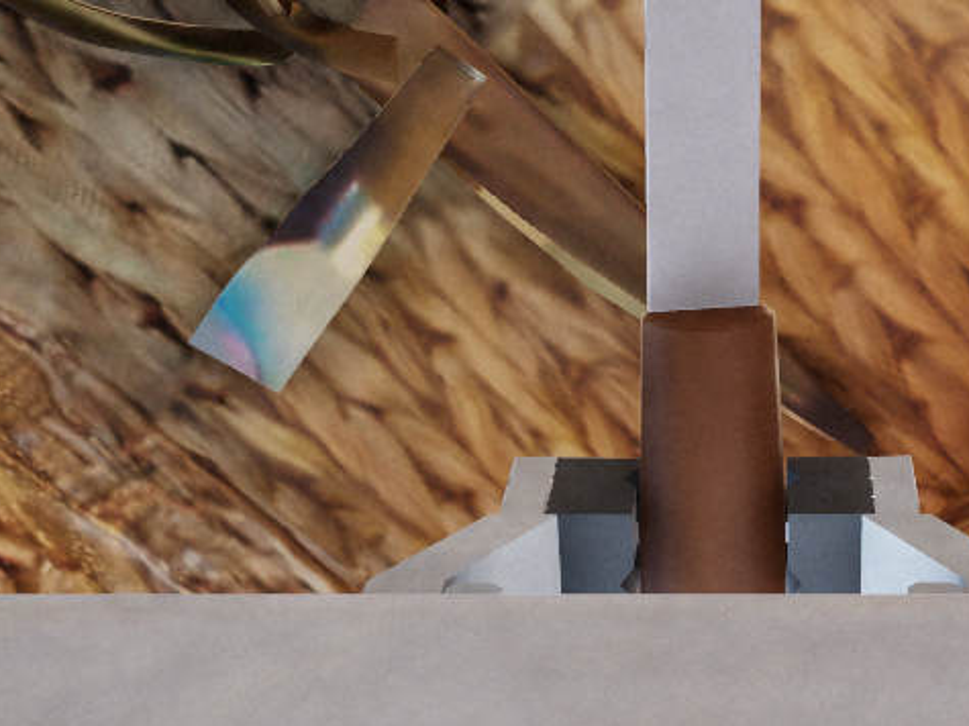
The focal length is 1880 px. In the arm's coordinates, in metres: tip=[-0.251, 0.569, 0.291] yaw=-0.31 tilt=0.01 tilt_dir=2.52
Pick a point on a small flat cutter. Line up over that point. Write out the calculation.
Small flat cutter: at (237, 327)
Spot straight below the gripper: (751, 50)
Gap right in the picture ≈ -0.122 m
Gap up in the picture ≈ -0.064 m
Picture right, in the arm's axes = (cos(yaw), sin(yaw)) = (cos(-0.31), sin(-0.31)) = (0.952, -0.305)
Picture up, in the arm's axes = (-sin(yaw), cos(yaw)) = (0.305, 0.952)
Move = gap right * picture right + gap up * picture up = -0.122 * (0.952, -0.305) + (-0.064) * (0.305, 0.952) = (-0.136, -0.024) m
Target = tip + move = (-0.251, 0.569) + (-0.136, -0.024) = (-0.387, 0.545) m
Distance to move = sqrt((-0.136)^2 + (-0.024)^2) = 0.138 m
Lined up to begin with (within 0.02 m)? 0.138 >= 0.02, so no
